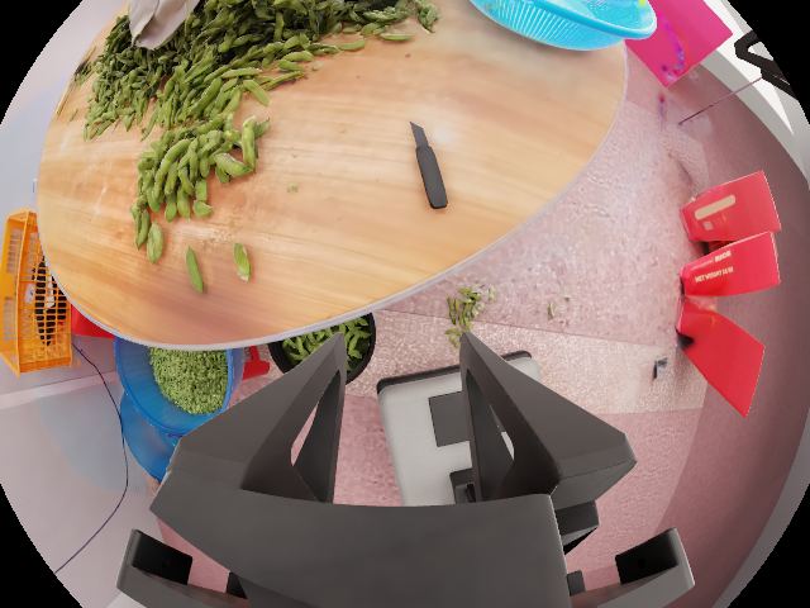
[request] Is the small black knife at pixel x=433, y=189 to the gripper's left or to its right? Format: JSON
[reply] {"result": "right"}
[request] lateral offset of the spot at pixel x=458, y=185 from the gripper fingers in metres? Format: JSON Use signs: + is right.
[reply] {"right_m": 0.048}
[request] Is the spot at pixel x=291, y=295 positioned less than 0.4 m from the arm's fingertips? Format: JSON
[reply] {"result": true}
[request] Determine how far the end effector tips are from the spot at pixel x=446, y=251. Answer in metres. Format: JSON
[reply] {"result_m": 0.142}
[request] How far should the end effector advance along its axis to be level with the small black knife in metres? Format: JSON
[reply] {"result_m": 0.158}
